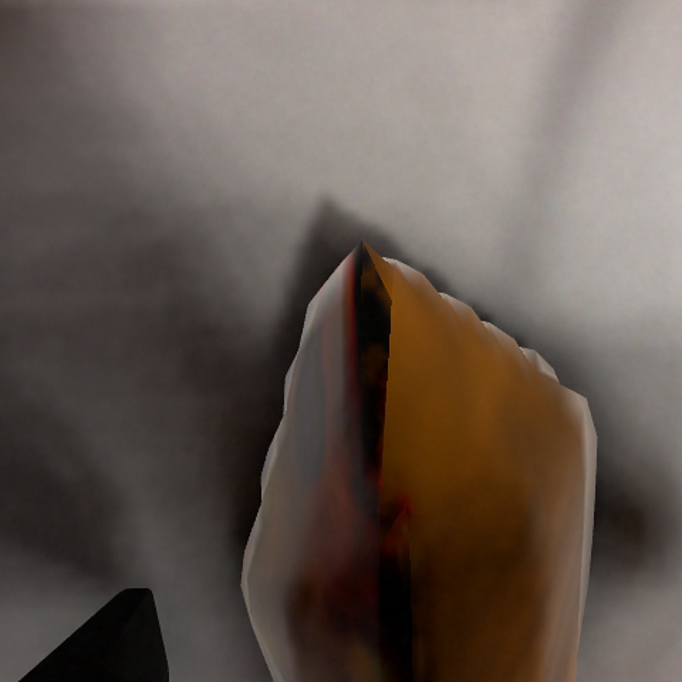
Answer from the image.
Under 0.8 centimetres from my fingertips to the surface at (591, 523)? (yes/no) No.
